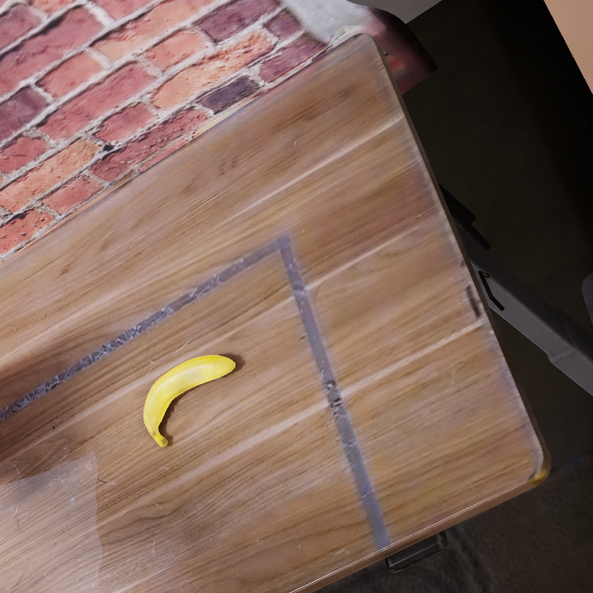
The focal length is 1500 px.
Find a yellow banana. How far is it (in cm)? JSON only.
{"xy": [184, 372], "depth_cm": 208.9}
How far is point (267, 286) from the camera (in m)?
2.105
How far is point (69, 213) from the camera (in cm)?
240.2
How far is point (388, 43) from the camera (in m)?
2.267
